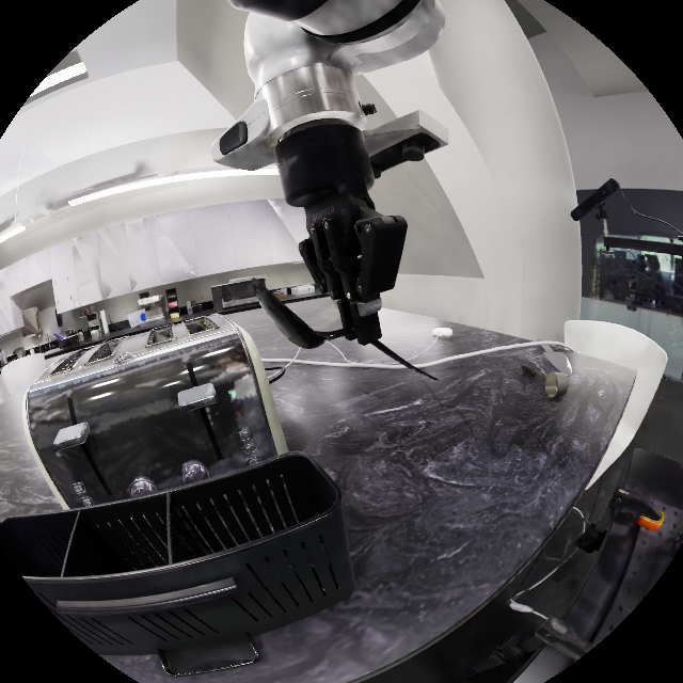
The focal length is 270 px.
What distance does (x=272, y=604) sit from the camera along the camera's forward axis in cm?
10.6

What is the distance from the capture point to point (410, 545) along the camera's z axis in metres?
0.182

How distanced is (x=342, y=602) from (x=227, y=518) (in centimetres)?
10.7

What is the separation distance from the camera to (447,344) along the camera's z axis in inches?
26.78

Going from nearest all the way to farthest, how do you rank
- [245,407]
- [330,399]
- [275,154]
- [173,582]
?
[173,582], [275,154], [245,407], [330,399]

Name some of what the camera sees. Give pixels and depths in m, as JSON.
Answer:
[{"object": "black utensil holder", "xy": [305, 572], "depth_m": 0.113}, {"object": "dark utensil", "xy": [297, 330], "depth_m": 0.188}, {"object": "metal measuring cup", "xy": [552, 386], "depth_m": 0.370}]

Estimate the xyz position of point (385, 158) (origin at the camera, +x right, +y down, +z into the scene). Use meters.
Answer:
(0.043, -0.179, 0.224)

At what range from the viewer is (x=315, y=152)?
0.156m

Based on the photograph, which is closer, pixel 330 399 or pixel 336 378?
pixel 330 399

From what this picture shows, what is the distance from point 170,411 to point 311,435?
20.8cm

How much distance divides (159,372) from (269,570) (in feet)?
0.593

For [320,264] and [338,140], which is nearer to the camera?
[338,140]

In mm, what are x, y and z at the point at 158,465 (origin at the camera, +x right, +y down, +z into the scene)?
(-167, 113, 192)

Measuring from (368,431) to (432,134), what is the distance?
0.351 meters

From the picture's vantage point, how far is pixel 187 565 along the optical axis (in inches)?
3.05

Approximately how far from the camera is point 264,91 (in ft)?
0.461

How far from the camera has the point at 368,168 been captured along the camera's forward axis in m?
0.177

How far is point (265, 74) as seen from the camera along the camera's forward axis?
133mm
